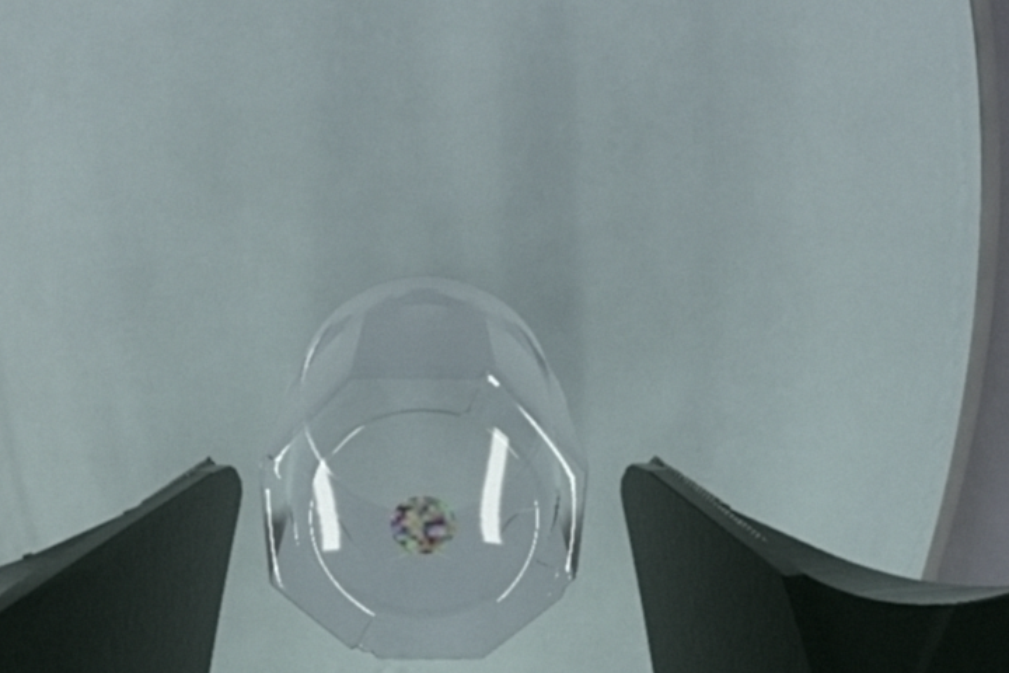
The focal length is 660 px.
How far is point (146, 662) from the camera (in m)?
0.095
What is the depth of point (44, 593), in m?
0.068
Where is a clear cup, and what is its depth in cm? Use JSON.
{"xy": [439, 501], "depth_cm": 12.6}
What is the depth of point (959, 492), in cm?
26.0
